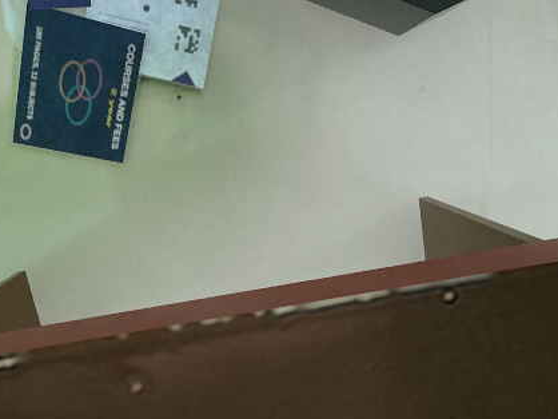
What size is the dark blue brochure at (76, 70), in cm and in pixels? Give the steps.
Physical size ≈ 26.8 cm
Endpoints: (62, 151), (86, 18)
Size in the image = √((86 − 62)² + (151 − 18)²) = 135 px
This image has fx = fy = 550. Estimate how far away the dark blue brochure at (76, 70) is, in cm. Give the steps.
Distance from the camera = focal length × physical size / size in the image = 550 × 26.8 / 135 = 109.2 cm
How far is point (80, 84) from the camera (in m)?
1.118
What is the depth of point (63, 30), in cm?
109.5
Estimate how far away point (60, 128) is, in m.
1.143
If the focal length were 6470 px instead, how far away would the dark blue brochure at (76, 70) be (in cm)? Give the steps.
Distance from the camera = focal length × physical size / size in the image = 6470 × 26.8 / 135 = 1284.4 cm
